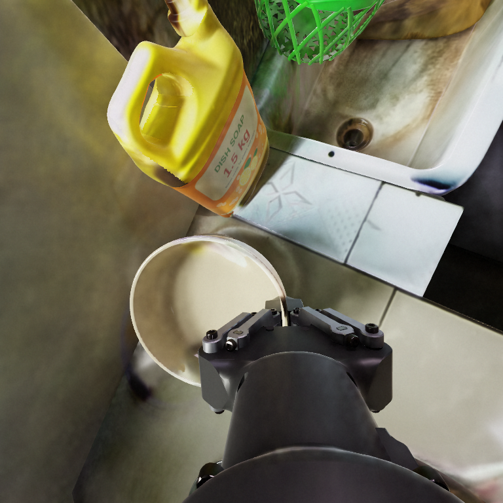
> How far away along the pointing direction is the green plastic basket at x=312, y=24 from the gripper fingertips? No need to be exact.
approx. 9 cm
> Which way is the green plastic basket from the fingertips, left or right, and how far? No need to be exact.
right: 4 cm
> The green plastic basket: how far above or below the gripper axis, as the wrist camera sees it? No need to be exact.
up: 31 cm
